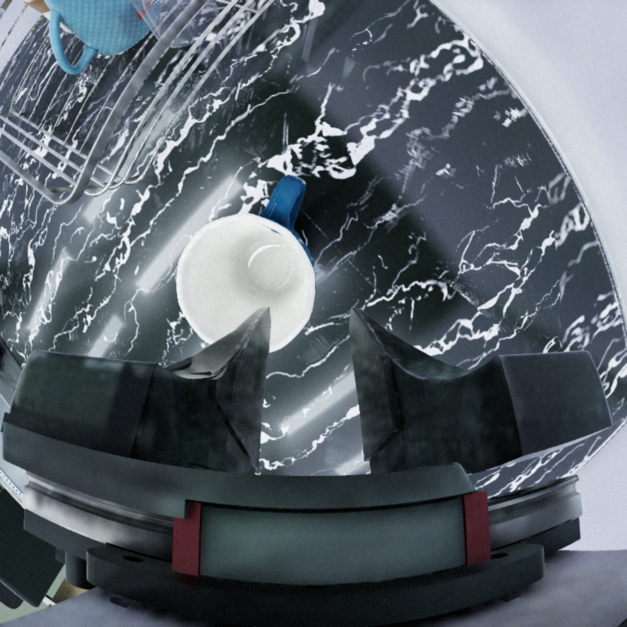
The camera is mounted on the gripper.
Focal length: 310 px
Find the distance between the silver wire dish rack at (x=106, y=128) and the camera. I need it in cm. 13.3 centimeters
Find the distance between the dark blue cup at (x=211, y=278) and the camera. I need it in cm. 21.8 centimeters
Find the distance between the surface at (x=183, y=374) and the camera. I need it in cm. 6.3 centimeters
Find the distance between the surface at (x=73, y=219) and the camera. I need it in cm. 25.9 centimeters
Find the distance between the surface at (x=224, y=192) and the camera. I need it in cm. 25.2 centimeters
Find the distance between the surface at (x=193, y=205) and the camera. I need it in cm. 25.6 centimeters
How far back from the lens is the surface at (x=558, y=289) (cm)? 26.4 centimeters
